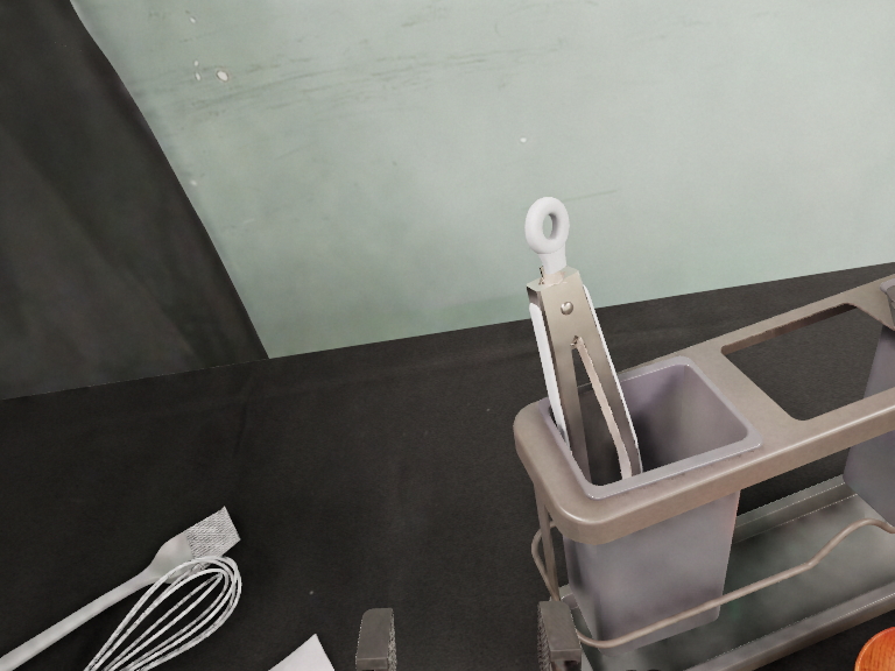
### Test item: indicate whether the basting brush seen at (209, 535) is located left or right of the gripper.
Left, that's it.

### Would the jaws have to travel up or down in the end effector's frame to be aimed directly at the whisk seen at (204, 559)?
Go down.

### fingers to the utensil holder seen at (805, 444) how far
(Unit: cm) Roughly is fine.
Roughly 13 cm.

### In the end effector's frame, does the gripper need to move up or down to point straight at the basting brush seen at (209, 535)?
Move the gripper down.

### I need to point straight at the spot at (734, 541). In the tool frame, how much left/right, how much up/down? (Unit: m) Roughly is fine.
You'd move 0.16 m right and 0.08 m down.

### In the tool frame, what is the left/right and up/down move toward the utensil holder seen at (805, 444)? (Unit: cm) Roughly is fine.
Go 12 cm right and 3 cm up.

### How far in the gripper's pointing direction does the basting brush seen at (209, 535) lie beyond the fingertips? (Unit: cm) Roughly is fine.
Something like 23 cm.

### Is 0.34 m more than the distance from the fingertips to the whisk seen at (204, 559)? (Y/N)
Y

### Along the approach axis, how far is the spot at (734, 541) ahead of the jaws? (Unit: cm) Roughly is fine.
16 cm along the approach axis.

